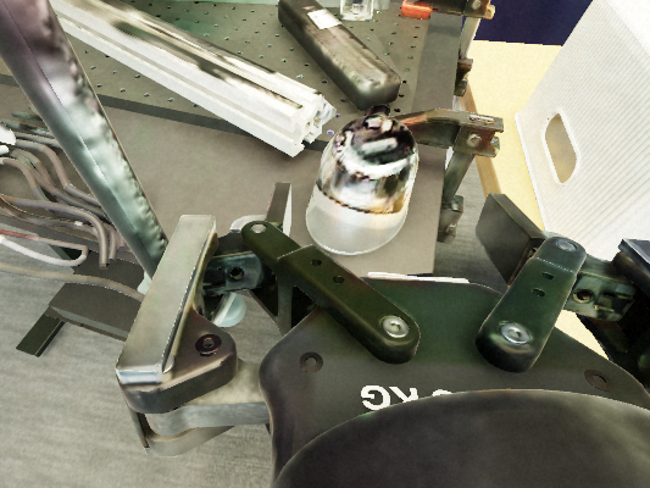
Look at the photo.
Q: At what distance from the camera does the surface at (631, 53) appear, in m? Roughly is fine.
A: I'd say 0.33 metres.
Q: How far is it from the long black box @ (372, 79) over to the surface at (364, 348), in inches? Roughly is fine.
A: 11 inches
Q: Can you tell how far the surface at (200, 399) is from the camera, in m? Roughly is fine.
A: 0.07 metres or so.
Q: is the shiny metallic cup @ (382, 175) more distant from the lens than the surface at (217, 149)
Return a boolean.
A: False
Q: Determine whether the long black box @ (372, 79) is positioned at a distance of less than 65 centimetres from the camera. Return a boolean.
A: True
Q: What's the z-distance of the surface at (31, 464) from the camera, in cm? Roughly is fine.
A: 83 centimetres.
